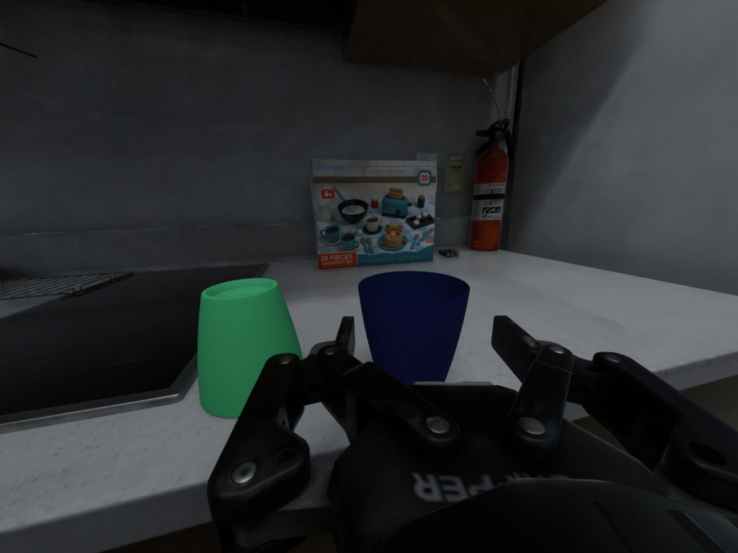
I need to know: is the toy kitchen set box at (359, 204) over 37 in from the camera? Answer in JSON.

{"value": false}

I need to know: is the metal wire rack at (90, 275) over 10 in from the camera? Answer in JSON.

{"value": true}

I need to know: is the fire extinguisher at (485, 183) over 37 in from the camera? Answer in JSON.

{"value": false}

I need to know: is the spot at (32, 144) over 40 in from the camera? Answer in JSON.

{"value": false}

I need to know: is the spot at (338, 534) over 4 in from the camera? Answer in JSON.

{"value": false}

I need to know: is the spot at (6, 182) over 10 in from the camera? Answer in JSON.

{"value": true}

